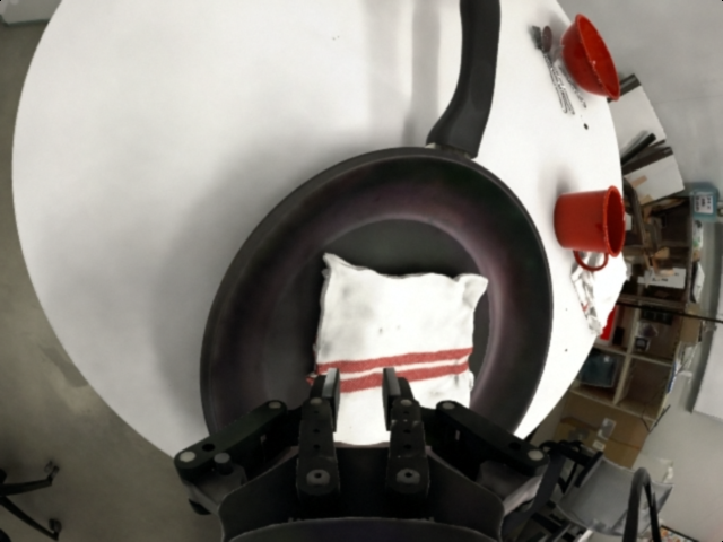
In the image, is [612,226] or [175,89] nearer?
[175,89]

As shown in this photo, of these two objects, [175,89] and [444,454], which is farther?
[175,89]

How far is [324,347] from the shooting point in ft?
0.69

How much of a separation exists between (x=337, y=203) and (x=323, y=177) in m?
0.04

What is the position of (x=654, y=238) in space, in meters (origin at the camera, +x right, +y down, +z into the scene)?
(1.625, -0.178, 1.172)

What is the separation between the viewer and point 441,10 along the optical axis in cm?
25.1

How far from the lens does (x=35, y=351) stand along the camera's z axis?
0.58 m

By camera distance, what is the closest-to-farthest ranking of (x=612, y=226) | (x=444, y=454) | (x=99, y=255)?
(x=444, y=454) < (x=99, y=255) < (x=612, y=226)

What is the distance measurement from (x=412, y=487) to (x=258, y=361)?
6.24 inches

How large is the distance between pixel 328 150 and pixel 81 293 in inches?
8.22

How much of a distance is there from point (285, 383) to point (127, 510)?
134.2 cm

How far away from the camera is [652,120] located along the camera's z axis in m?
0.68

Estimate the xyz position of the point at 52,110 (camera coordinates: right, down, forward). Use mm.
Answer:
(-225, -117, 123)

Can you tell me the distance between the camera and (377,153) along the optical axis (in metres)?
0.17

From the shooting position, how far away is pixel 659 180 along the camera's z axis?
101.4 cm

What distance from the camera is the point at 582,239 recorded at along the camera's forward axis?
1.048 feet

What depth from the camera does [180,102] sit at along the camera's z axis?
16.9 cm
